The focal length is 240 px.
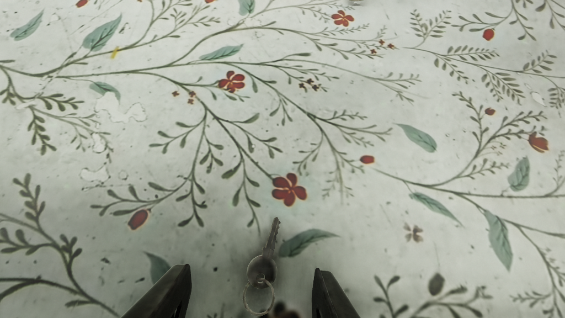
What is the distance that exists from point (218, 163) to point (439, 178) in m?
0.124

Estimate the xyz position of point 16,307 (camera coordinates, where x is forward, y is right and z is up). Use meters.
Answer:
(0.110, -0.121, -0.068)

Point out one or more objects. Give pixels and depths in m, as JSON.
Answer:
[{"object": "grey key", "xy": [258, 263], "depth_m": 0.115}]

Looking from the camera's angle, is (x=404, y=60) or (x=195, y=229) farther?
(x=404, y=60)

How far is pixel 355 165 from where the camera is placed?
136 mm

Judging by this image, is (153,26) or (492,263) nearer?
(492,263)

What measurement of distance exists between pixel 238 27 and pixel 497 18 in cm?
18.3

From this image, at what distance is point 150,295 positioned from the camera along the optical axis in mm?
73

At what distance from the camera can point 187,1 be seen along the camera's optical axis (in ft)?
0.532

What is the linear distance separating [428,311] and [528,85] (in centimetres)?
15.6

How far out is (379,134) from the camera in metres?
0.142

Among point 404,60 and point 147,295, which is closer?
point 147,295

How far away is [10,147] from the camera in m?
0.129

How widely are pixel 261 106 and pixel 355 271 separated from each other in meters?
0.102

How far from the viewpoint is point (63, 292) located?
0.368 ft

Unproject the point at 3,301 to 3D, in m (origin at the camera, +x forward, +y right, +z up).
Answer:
(0.110, -0.128, -0.065)

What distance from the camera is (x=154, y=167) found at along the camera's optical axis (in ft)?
0.428

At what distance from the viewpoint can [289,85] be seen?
0.487 ft
